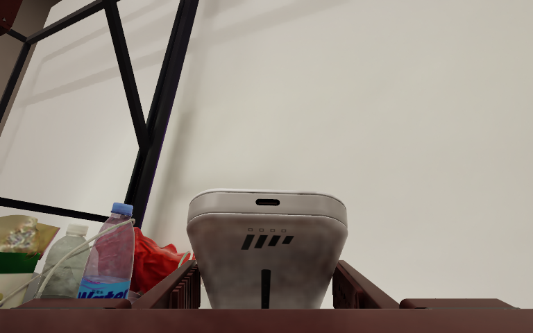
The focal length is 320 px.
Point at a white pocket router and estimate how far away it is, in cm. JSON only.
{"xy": [253, 234], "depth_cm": 11.6}
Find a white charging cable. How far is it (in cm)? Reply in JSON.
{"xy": [47, 279], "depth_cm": 38.1}
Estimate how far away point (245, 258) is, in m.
0.130
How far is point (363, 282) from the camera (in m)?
0.120
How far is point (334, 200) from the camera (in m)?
0.117
